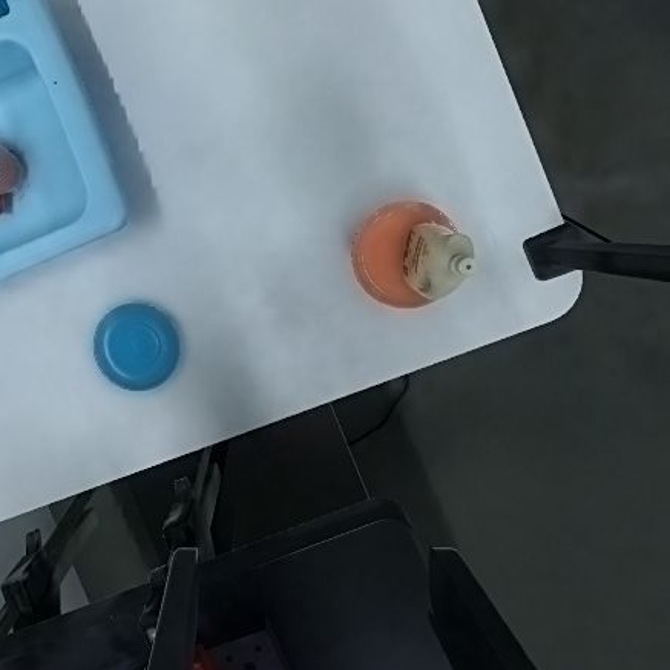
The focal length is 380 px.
* **point (282, 227) range from camera:** 393 mm
* **measured depth of point (382, 647):** 406 mm
* **the blue plate at pixel (140, 361) camera range:** 400 mm
